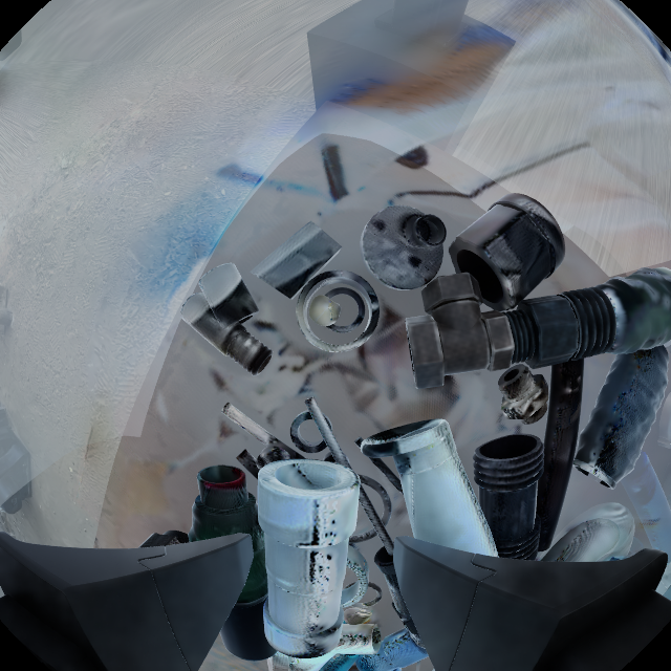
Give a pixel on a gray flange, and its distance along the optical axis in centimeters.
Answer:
(411, 249), 12.1 centimeters

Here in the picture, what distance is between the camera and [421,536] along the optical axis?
0.337 ft

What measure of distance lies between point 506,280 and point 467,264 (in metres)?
0.034

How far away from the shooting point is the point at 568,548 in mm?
112

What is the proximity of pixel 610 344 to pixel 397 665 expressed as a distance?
0.220 metres

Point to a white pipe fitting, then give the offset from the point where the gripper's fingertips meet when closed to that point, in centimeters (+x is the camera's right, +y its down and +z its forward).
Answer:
(424, 462), offset (3.8, -2.1, 2.2)

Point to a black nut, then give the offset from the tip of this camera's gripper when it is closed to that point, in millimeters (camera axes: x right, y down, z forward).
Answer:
(531,250), offset (83, -104, 18)

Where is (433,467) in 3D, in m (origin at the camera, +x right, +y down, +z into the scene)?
(0.038, 0.050, 0.104)

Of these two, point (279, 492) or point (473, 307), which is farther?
point (473, 307)

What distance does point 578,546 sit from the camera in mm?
108

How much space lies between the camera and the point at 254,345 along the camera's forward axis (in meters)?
0.130

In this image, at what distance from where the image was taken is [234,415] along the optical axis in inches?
5.36

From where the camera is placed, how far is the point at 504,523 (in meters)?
0.109

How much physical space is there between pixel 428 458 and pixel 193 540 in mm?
110

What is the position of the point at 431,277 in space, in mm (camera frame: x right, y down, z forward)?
(41, -25, 123)

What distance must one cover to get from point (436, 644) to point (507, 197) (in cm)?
15.9

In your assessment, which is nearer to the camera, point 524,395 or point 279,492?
point 279,492

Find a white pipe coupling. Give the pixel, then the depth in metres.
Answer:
[308,553], 0.091 metres

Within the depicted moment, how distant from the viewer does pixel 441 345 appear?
11.2 centimetres

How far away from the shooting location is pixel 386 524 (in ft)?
0.437
